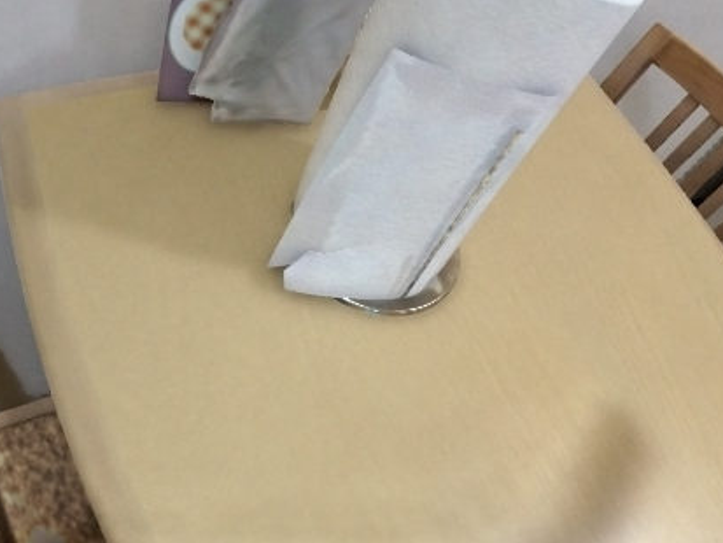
**So how far away from us is the white paper at pixel (457, 135) in this picture?
[A] 35.4 cm [B] 19.6 cm**
[A] 35.4 cm

**How far away from the viewer does the bag at pixel (277, 21) sit?
[A] 121.8 cm [B] 74.9 cm [C] 46.0 cm [D] 198.3 cm**
[C] 46.0 cm

**Between the spot at (520, 387) and the spot at (662, 272), which is at greater depth?
[A] the spot at (520, 387) [B] the spot at (662, 272)**
[B] the spot at (662, 272)

